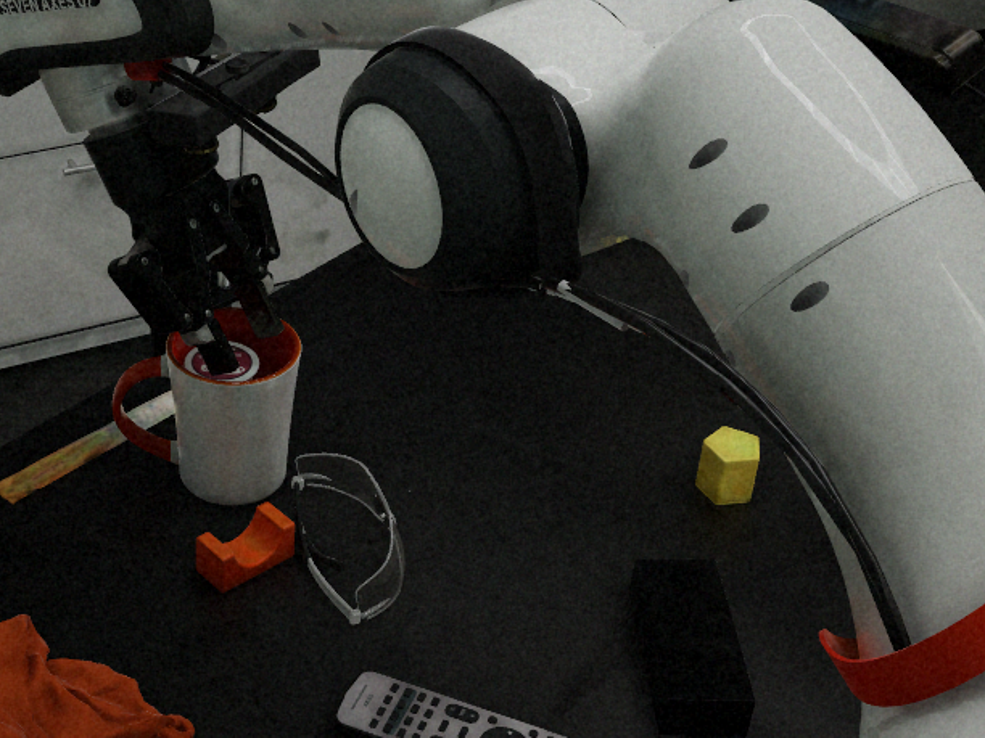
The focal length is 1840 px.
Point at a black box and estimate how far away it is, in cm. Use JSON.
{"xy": [683, 679], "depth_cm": 110.3}
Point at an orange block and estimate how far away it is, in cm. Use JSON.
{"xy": [277, 529], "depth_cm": 120.2}
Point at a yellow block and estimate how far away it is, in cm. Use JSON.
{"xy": [729, 454], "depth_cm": 126.9}
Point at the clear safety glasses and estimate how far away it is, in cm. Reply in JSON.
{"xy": [375, 592], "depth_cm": 116.6}
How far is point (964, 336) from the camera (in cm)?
61.5
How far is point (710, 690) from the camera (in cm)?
109.6
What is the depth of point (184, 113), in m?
1.066
